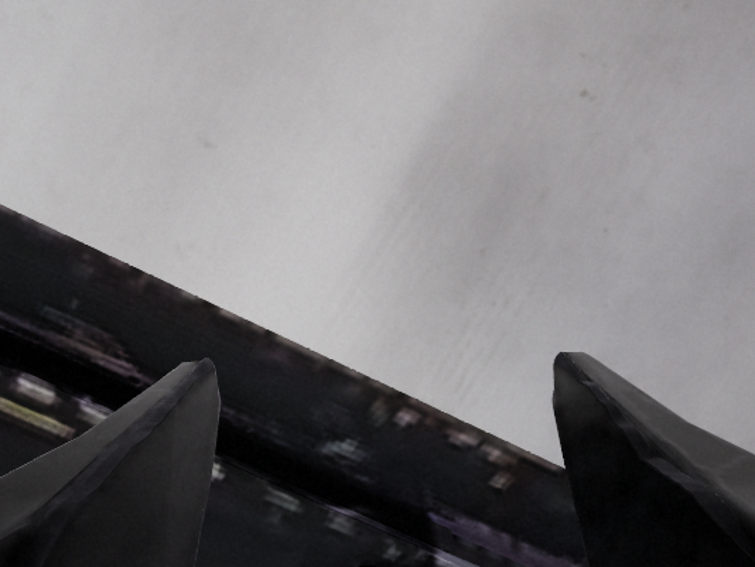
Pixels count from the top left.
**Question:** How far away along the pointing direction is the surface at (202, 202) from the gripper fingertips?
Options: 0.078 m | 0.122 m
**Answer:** 0.078 m

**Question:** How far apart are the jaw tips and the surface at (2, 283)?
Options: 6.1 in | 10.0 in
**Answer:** 6.1 in

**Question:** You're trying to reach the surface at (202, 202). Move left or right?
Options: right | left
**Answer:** left

